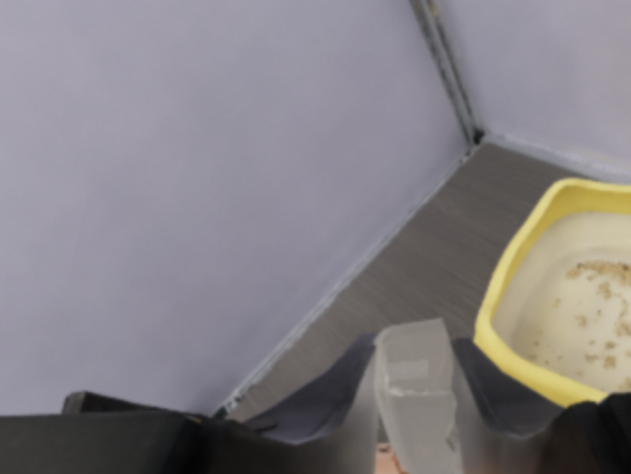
further back: the clear plastic scoop at pixel (423, 353) or the point at (419, 229):
the point at (419, 229)
distance camera to the point at (336, 316):
0.756 metres
the point at (586, 395) to the point at (336, 316) straight line:
0.466 metres
the point at (258, 396) depth value:
0.743 metres
lens-to-point at (504, 167) distance:
0.749 metres
